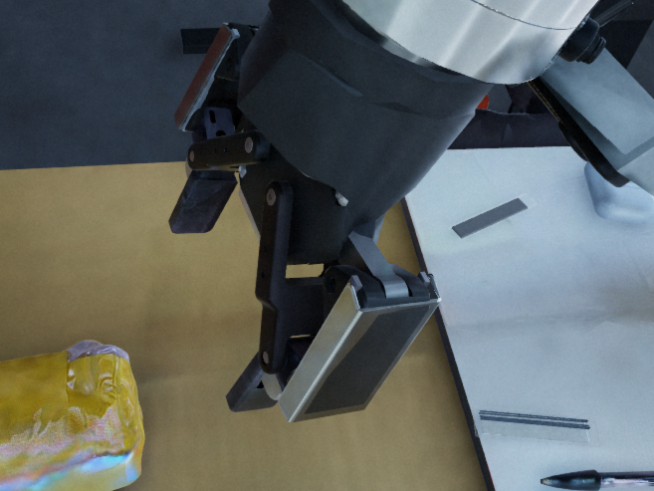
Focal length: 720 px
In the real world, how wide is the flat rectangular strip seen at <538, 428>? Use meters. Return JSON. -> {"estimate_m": 0.017}
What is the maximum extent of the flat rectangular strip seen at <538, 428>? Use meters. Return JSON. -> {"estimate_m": 0.067}
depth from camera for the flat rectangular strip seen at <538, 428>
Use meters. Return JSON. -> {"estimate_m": 0.382}
